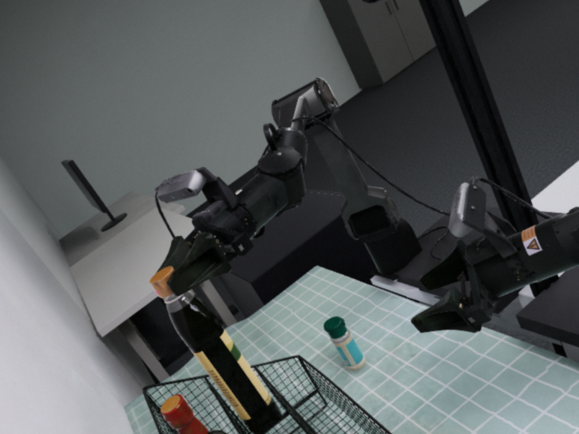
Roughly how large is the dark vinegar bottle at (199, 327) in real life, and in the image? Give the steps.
Physical span ~ 24.6 cm
Edges: (158, 271), (272, 427)
Span in the image = sqrt((272 - 158)**2 + (427 - 271)**2) = 193 px
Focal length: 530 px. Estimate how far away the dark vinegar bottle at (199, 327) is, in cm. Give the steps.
Depth = focal length * physical span / span in the image = 530 * 24.6 / 193 = 67.6 cm
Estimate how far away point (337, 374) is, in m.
0.977
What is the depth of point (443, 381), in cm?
82.9
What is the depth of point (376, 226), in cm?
105.0
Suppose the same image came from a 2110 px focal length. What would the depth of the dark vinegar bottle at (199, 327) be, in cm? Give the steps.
Depth = focal length * physical span / span in the image = 2110 * 24.6 / 193 = 268.9 cm
